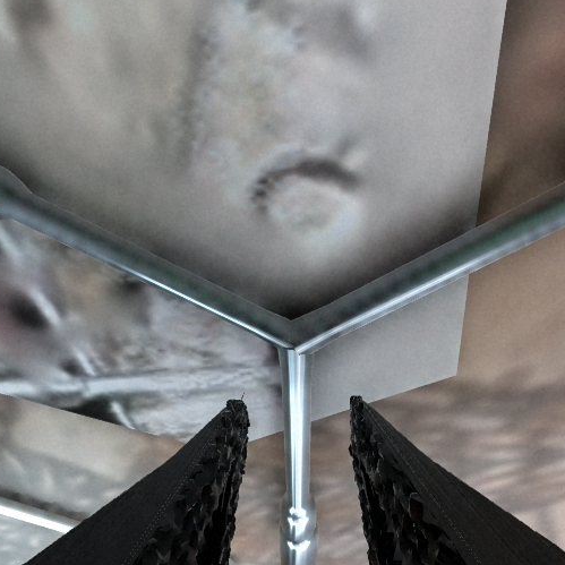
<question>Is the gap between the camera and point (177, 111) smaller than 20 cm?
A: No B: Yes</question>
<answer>B</answer>
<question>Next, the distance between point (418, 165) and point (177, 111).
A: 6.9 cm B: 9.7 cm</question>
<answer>A</answer>
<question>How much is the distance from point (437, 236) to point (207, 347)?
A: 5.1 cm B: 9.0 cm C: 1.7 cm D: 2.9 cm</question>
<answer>B</answer>
